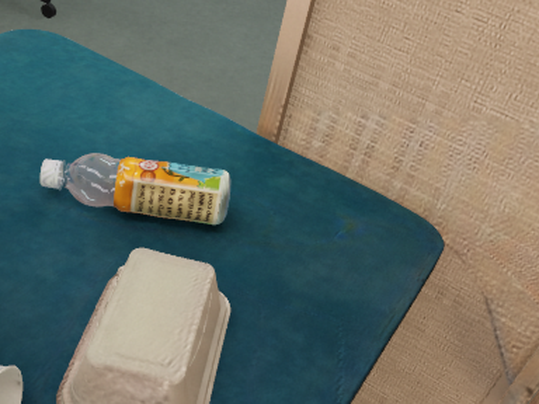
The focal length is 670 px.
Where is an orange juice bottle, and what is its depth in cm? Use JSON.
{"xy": [134, 178], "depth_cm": 69.2}
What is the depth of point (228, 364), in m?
0.596
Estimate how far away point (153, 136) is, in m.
0.859
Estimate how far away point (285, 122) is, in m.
0.933
